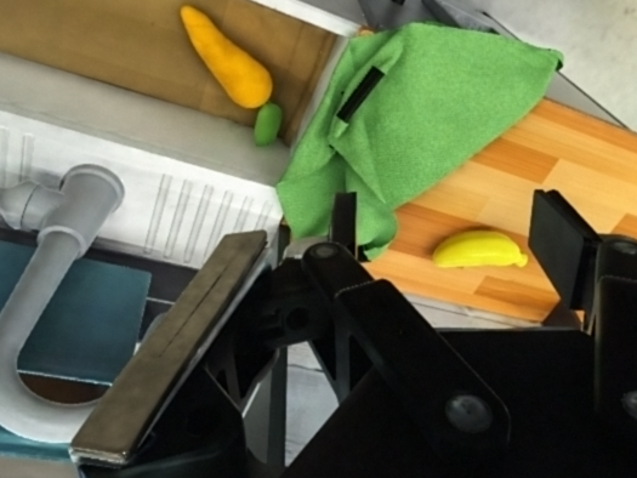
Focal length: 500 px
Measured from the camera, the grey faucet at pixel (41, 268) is 35.6cm away.
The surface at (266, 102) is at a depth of 48.2cm.
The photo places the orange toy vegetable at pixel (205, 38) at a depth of 43.1cm.
